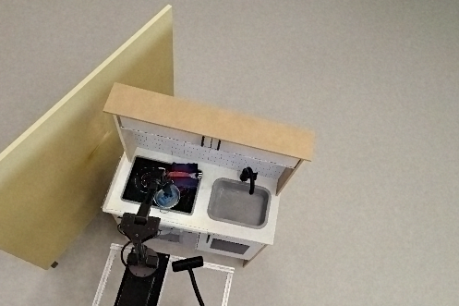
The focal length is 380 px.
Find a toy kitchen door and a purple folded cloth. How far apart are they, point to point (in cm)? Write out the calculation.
Toy kitchen door: pixel (243, 247), depth ≈ 163.0 cm
Purple folded cloth: pixel (180, 183), depth ≈ 148.9 cm
Offset in the image plane ≈ 37.1 cm
Depth offset = 163.0 - 148.9 = 14.1 cm
Total distance = √(offset in the image plane² + depth offset²) = √(37.1² + 14.1²) = 39.7 cm
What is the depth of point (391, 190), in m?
2.48
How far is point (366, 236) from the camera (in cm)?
231.5
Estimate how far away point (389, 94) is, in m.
2.81
